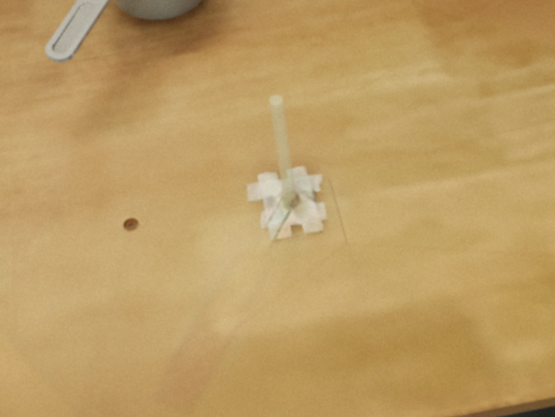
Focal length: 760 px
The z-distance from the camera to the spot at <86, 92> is 52.8 centimeters.
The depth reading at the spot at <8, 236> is 47.1 centimeters.
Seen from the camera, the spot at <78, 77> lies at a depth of 53.5 centimeters.
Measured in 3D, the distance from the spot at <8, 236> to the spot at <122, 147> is 9.2 centimeters.
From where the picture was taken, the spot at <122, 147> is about 50.3 centimeters away.
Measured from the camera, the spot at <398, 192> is 48.2 centimeters away.
